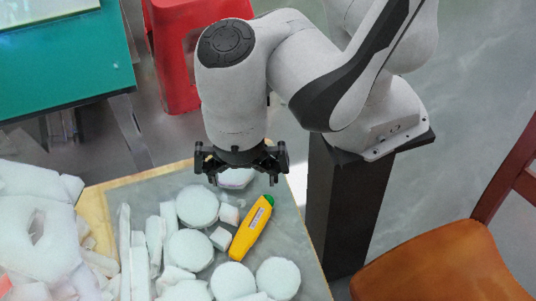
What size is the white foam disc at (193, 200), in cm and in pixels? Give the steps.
Physical size ~ 8.8 cm
Endpoints: (186, 186), (207, 226)
Size in pixels = sqrt((207 - 186)**2 + (226 - 186)**2) = 45 px
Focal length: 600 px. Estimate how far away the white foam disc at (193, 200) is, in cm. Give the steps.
Distance from the camera = focal length * physical size / size in pixels = 600 * 8.8 / 45 = 117.3 cm
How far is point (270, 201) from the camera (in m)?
1.15
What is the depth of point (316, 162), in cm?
136.7
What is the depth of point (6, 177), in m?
1.04
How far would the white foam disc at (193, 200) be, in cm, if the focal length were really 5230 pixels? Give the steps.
Distance from the camera = focal length * physical size / size in pixels = 5230 * 8.8 / 45 = 1022.8 cm
